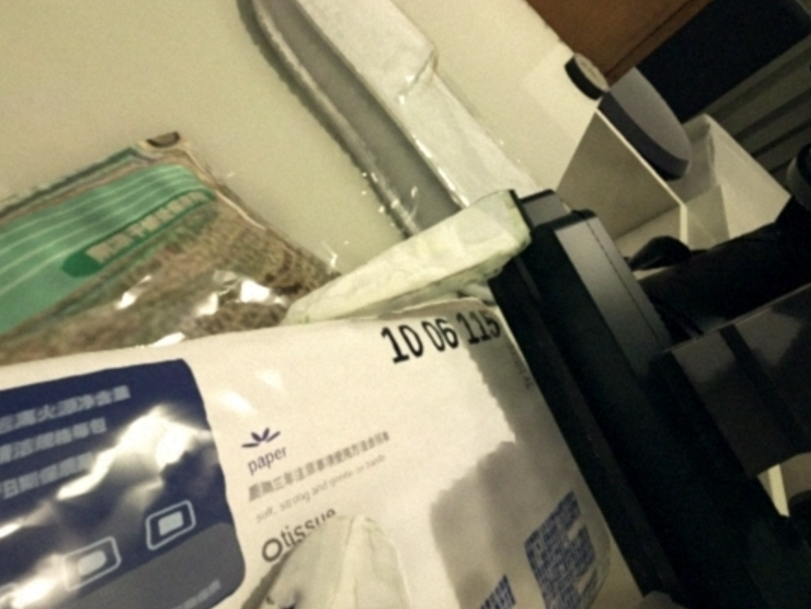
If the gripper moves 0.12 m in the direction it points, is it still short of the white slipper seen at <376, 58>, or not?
yes
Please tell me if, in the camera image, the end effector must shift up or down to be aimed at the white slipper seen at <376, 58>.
up
